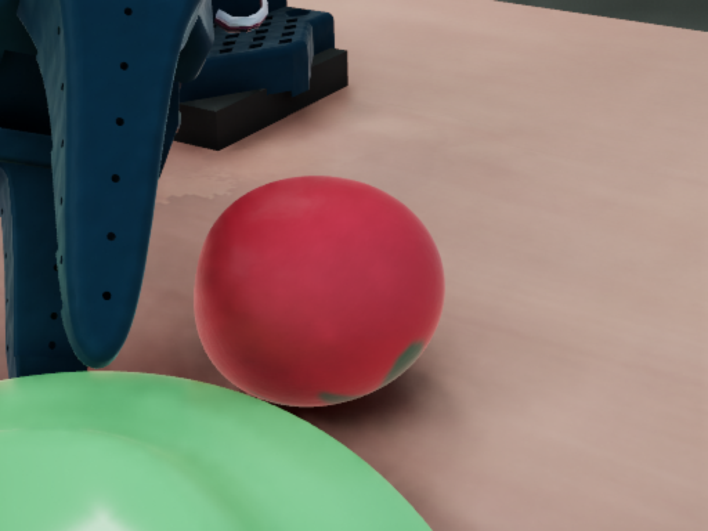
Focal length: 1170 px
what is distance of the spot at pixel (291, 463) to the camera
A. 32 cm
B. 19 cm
B

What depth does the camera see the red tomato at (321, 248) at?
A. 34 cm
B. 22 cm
B

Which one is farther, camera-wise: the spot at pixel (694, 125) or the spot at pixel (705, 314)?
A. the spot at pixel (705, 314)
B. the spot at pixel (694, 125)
B

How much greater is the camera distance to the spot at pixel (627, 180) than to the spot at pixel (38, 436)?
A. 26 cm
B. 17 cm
B

